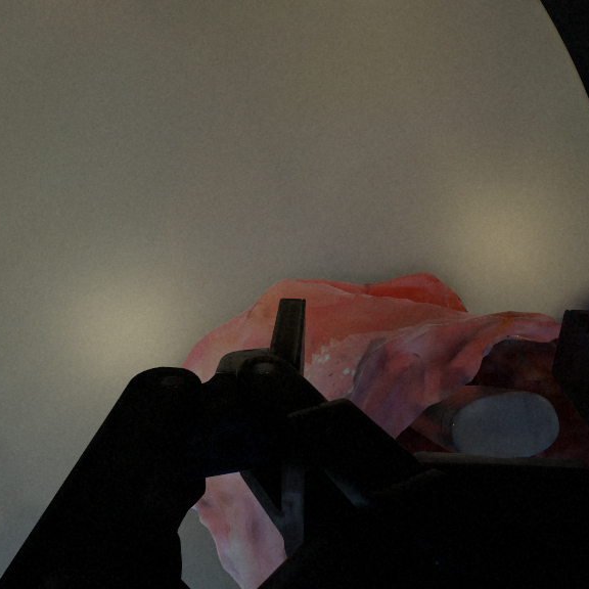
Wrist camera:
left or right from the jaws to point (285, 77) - Left.
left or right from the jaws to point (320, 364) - Left.
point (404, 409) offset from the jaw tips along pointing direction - 0.7 cm.
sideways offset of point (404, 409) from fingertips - Left by 0.3 cm.
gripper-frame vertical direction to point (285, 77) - Up.
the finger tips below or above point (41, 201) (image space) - Below.
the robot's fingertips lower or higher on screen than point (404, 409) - Higher.
